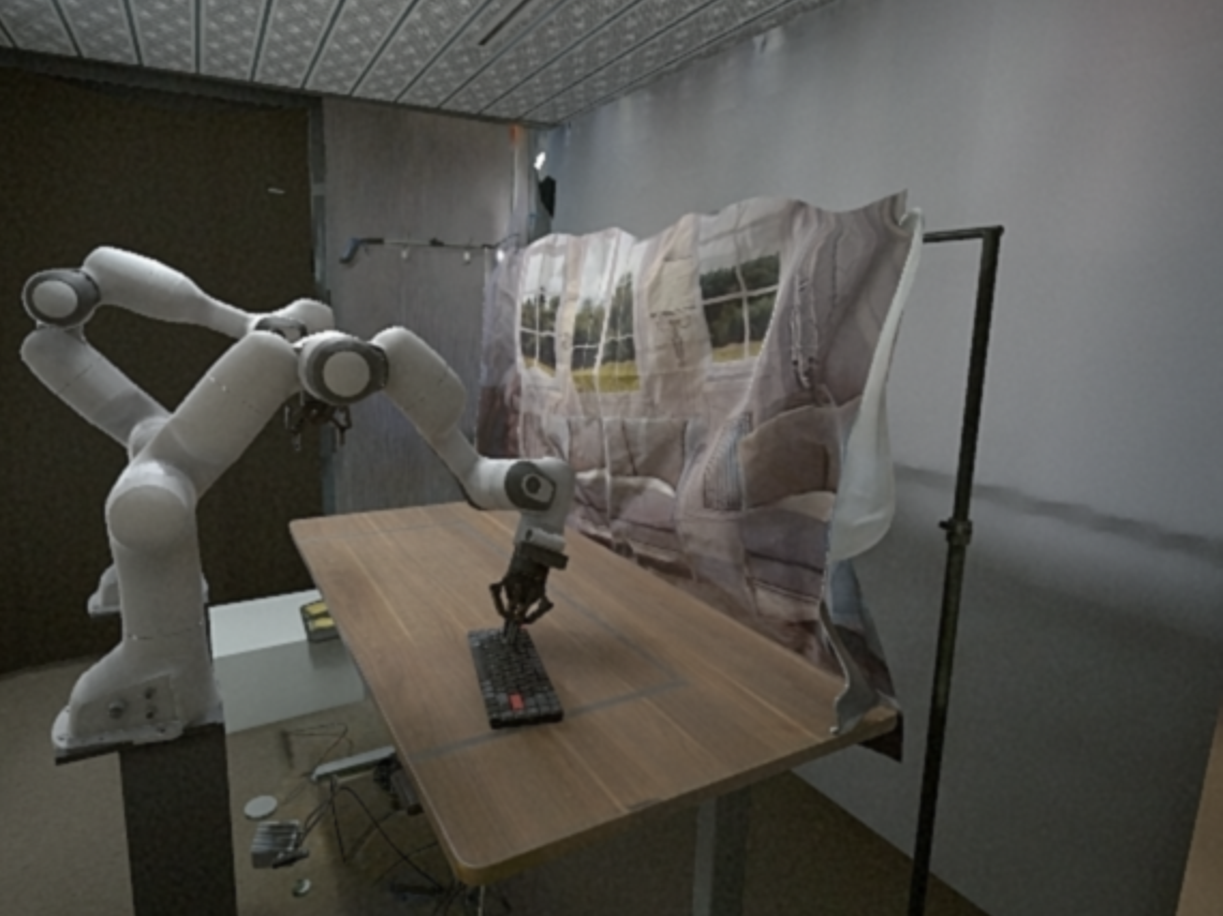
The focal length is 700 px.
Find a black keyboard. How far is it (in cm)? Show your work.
Position in the image: (531, 687)
Endpoints: (478, 685), (544, 669)
Size in pixels = sqrt((544 - 478)**2 + (685 - 669)**2) = 68 px
True size ~ 11.7 cm
Depth = focal length * true size / size in pixels = 700 * 11.7 / 68 = 120.4 cm
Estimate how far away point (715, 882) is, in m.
1.027
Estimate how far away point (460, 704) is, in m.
1.119
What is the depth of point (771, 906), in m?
1.796
